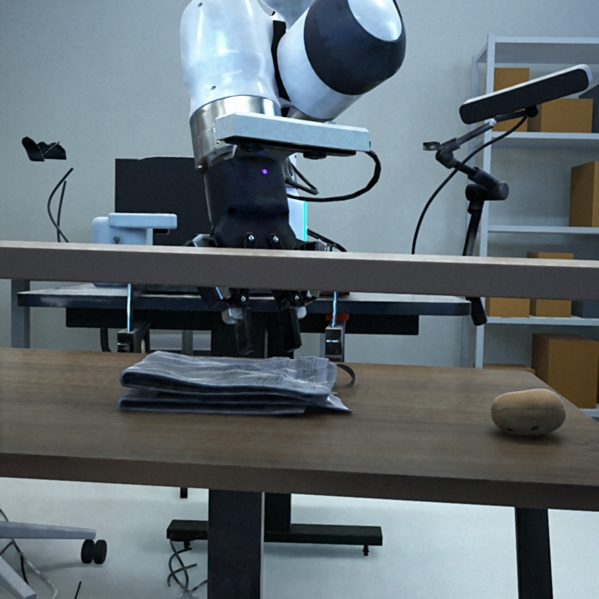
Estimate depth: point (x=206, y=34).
73.0 cm.

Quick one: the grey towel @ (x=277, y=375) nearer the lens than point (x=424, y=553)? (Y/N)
Y.

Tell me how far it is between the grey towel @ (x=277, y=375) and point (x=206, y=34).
32.8 cm.

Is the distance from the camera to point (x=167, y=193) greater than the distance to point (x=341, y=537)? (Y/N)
Y.

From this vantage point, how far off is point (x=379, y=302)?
100.9 cm.

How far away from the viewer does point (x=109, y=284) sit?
121.4 cm.

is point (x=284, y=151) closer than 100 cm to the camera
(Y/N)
Y.

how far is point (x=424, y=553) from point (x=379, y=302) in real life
138.7 cm.

